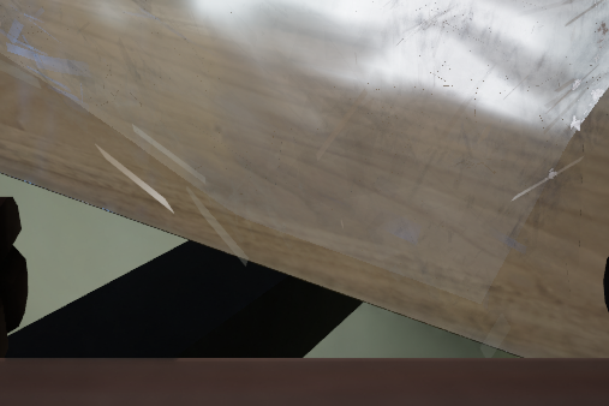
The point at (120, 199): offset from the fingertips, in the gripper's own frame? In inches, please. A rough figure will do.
left: 3 inches, then down: 6 inches, then forward: 12 inches
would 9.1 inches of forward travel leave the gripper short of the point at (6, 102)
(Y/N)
Y
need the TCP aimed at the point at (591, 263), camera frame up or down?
down
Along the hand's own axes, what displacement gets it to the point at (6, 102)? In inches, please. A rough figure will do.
left: 6 inches, then down: 4 inches, then forward: 14 inches
